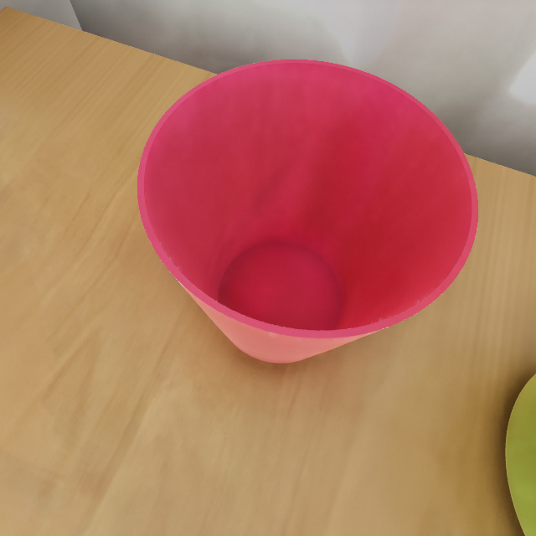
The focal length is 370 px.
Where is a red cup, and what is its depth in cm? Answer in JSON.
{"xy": [235, 192], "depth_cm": 13.3}
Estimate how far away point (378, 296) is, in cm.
11.9
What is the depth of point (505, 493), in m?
0.134
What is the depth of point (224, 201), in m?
0.132
